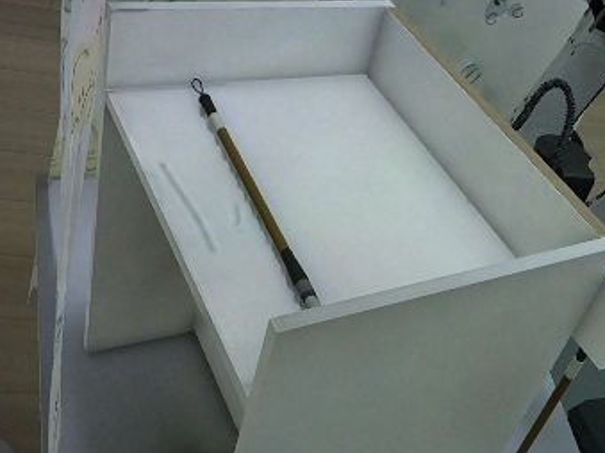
Prompt: I'm checking: pixel x=225, y=373 further than 100 cm from the camera?
a) Yes b) No
Response: b

Prompt: Of the two, pixel x=181, y=345 and the brown calligraphy brush located at x=213, y=116, which is closest to the camera?
a) pixel x=181, y=345 b) the brown calligraphy brush located at x=213, y=116
Response: b

Prompt: How much further from the lens than pixel x=140, y=13 is pixel x=97, y=359?
a) 15 cm b) 24 cm
Response: b

Prompt: How far is the white box located at x=339, y=129 from the brown calligraphy brush located at x=213, y=116?
a) 11 cm b) 18 cm
Response: a

